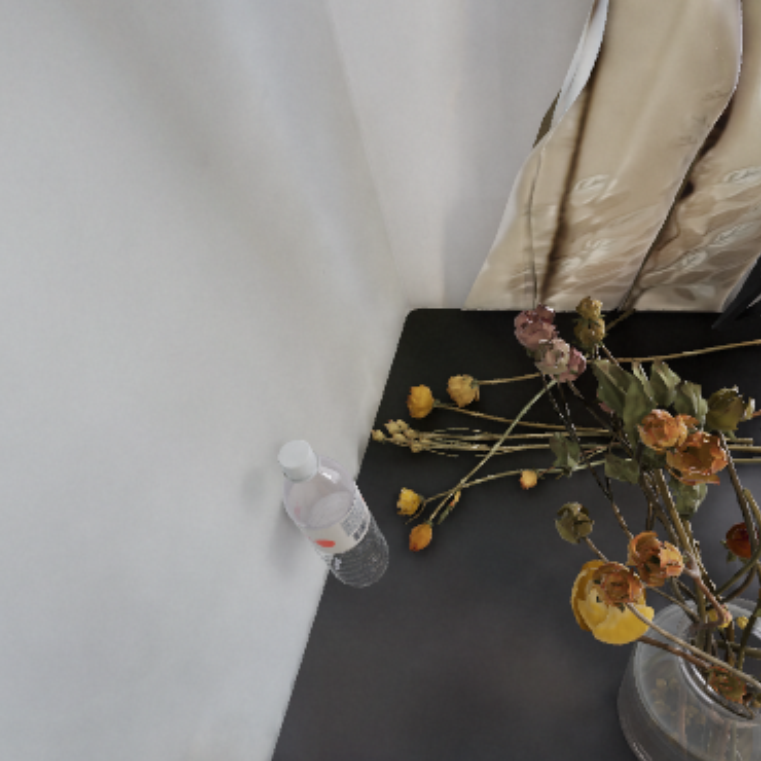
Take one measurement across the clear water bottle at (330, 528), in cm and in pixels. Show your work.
Actual span ~ 6.0 cm
Endpoints: (310, 542), (366, 506)
Apparent span = sqrt((366 - 310)**2 + (542 - 506)**2) = 67 px
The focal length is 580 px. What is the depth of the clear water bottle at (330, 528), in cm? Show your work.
Distance from the camera = focal length * actual span / apparent span = 580 * 6.0 / 67 = 51.9 cm
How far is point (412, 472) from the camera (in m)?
0.679
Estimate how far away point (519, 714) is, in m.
0.500
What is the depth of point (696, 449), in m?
0.199
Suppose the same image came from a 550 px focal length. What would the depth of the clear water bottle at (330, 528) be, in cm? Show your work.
Distance from the camera = focal length * actual span / apparent span = 550 * 6.0 / 67 = 49.3 cm
